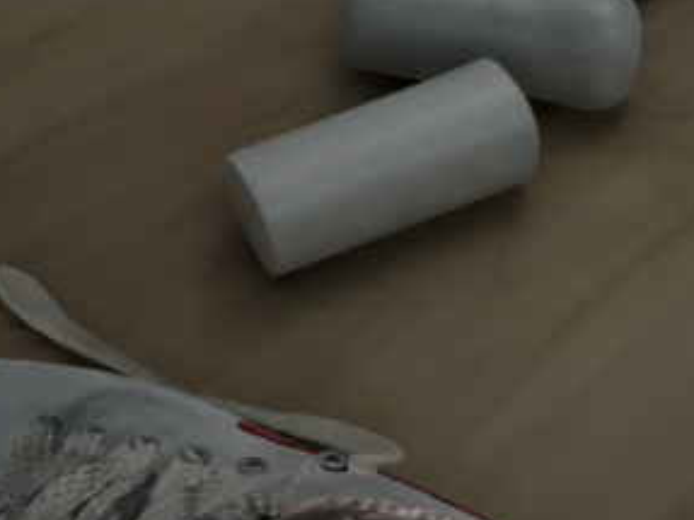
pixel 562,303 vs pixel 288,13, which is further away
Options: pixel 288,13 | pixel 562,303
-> pixel 288,13
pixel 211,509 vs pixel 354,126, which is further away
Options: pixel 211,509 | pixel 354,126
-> pixel 354,126
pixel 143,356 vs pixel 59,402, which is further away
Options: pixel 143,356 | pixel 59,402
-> pixel 143,356
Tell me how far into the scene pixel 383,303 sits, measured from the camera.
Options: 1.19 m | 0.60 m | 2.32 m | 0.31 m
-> 0.31 m
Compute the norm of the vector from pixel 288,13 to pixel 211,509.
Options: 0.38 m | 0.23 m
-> 0.23 m
